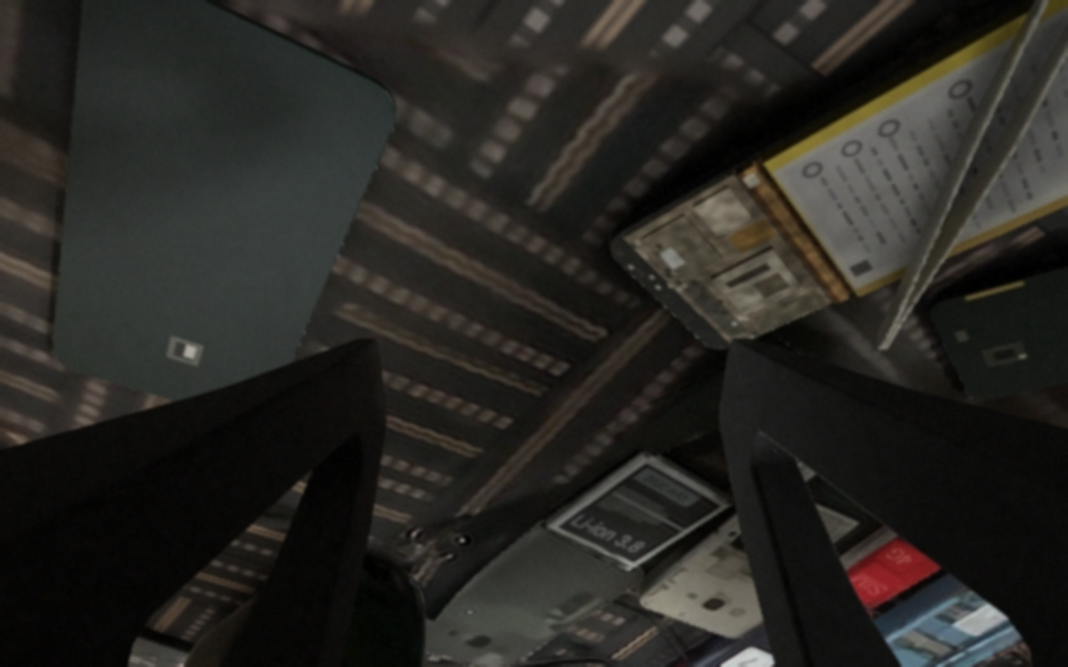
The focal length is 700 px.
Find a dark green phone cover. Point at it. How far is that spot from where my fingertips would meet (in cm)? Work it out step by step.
Where the fingertips would meet: at (553, 377), depth ~ 10.2 cm
Dark green phone cover: at (149, 299), depth ~ 21.5 cm
Forward = object depth - fingertip depth = 21.5 - 10.2 = 11.3 cm
Right of the fingertips ~ -12.1 cm
Down from the fingertips ~ -1.7 cm
Total distance = sqrt(forward**2 + right**2 + down**2) = sqrt(11.3**2 + (-12.1)**2 + (-1.7)**2) = 16.6 cm
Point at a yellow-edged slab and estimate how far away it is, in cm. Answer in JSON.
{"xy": [863, 234], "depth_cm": 19.5}
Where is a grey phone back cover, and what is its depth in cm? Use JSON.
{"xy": [508, 602], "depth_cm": 34.3}
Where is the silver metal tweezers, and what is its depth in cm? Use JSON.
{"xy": [928, 245], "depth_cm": 18.6}
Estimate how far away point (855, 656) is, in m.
0.07
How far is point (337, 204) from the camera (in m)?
0.19
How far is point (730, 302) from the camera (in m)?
0.22
